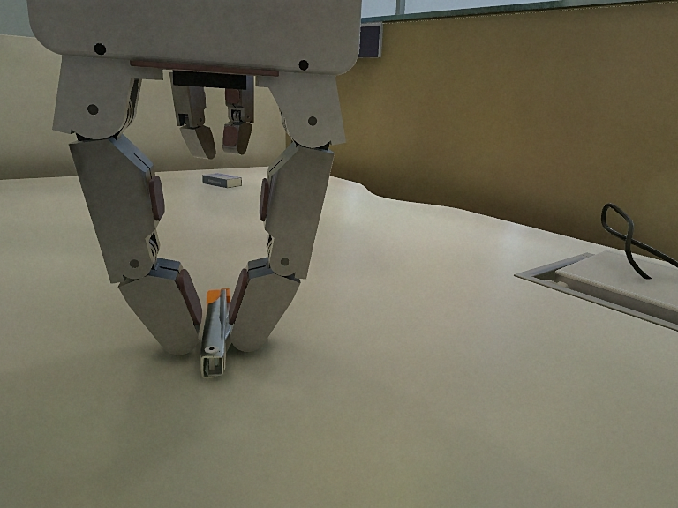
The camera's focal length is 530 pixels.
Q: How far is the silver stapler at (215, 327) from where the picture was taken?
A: Around 32.6 centimetres
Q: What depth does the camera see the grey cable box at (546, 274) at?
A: Around 50.0 centimetres
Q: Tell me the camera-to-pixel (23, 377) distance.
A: Around 29.5 centimetres
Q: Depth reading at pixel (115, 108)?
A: Around 26.8 centimetres
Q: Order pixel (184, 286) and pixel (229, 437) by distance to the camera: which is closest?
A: Pixel (229, 437)
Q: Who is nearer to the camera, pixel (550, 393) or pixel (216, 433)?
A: Pixel (216, 433)
